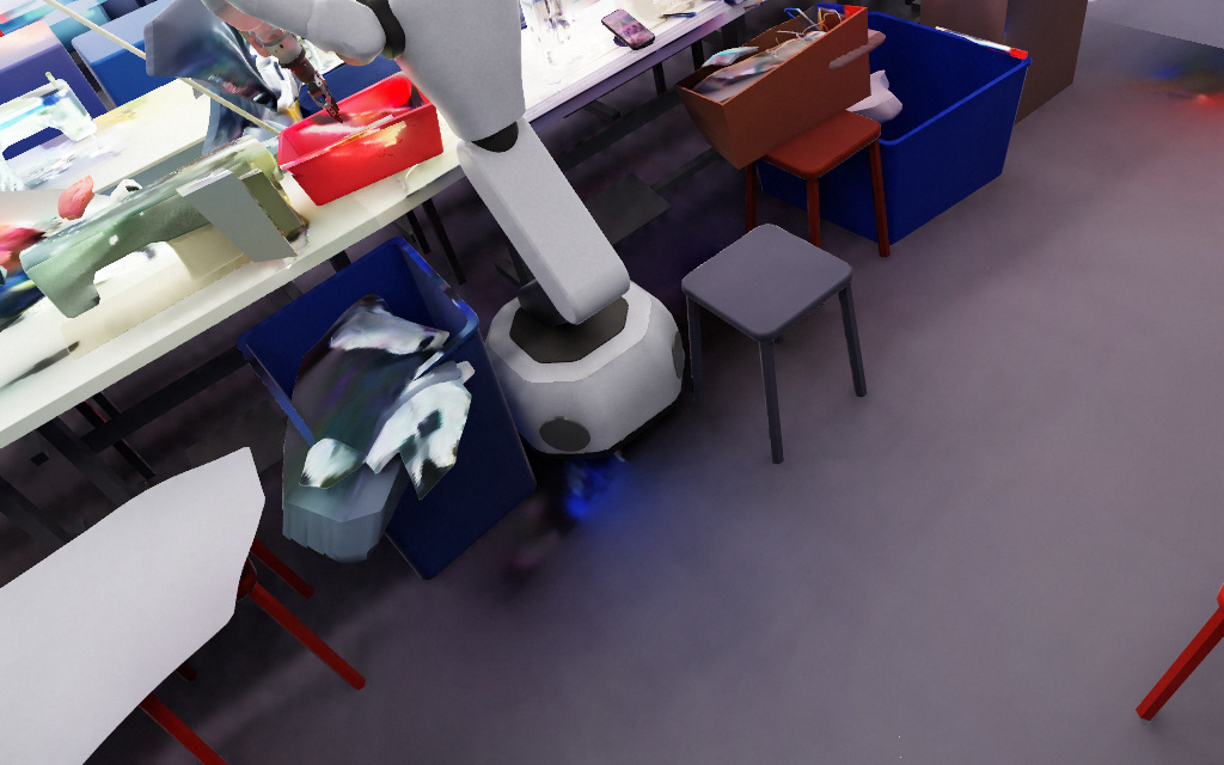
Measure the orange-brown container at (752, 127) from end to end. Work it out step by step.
Actual span ~ 53.7 cm
Edge pixels: (697, 126), (867, 30)
Apparent span = sqrt((867 - 697)**2 + (126 - 30)**2) = 195 px
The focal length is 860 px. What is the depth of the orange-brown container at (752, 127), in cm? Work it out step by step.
Depth = focal length * actual span / apparent span = 860 * 53.7 / 195 = 236.8 cm
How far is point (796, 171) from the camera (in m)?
2.38
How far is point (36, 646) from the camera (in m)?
1.73
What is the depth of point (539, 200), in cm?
204.0
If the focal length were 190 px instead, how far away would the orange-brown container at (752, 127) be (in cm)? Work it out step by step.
Depth = focal length * actual span / apparent span = 190 * 53.7 / 195 = 52.3 cm
